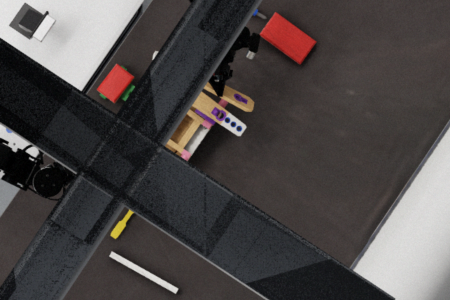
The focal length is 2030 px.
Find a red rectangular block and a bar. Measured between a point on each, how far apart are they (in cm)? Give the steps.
Red rectangular block: pixel (282, 29), depth ≈ 462.3 cm
Bar: pixel (116, 257), depth ≈ 455.4 cm
Gap across the image ≈ 63.7 cm
Depth gap = 462.3 − 455.4 = 6.9 cm
Straight-line distance = √(gap across the image² + depth gap²) = √(63.7² + 6.9²) = 64.1 cm
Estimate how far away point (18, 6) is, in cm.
462.6
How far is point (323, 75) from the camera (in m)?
4.640
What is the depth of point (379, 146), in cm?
462.4
